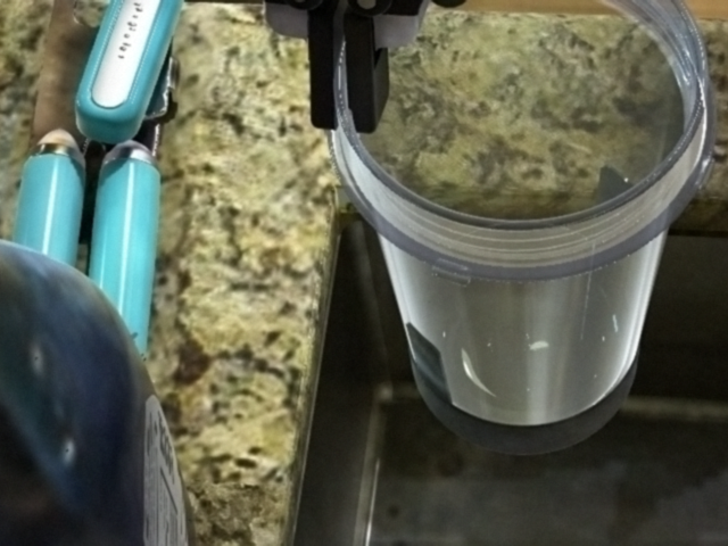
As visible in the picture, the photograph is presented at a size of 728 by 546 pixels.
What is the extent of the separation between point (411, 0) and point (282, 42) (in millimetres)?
296

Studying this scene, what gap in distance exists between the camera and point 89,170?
2.498ft

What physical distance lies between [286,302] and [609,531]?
0.647 feet

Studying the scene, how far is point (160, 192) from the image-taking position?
752 mm

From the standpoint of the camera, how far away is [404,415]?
0.864 metres

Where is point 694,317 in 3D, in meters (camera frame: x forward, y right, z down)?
(0.789, 0.134, 0.018)

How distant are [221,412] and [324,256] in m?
0.074

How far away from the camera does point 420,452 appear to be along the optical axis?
0.854 m

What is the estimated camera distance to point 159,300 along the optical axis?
72.6cm

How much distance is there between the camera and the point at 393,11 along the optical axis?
497 mm

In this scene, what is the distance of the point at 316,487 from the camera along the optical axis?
2.397ft

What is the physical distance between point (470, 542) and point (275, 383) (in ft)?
0.549

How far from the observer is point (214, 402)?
70.0cm

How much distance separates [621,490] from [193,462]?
22.7 cm

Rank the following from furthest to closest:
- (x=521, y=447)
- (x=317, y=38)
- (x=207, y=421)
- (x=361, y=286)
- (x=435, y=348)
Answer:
(x=361, y=286) → (x=207, y=421) → (x=521, y=447) → (x=435, y=348) → (x=317, y=38)

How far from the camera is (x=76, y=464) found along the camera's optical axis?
479mm

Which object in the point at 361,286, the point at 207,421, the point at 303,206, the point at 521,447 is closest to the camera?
the point at 521,447

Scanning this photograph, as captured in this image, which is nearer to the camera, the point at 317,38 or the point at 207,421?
the point at 317,38

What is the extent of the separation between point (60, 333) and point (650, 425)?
1.380 ft

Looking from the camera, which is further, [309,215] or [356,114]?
[309,215]

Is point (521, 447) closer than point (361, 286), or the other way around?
point (521, 447)

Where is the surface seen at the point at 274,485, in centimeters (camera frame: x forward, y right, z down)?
(68.0, -3.1, 7.4)

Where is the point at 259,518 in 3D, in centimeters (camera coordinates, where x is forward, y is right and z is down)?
(67.4, -3.6, 8.5)
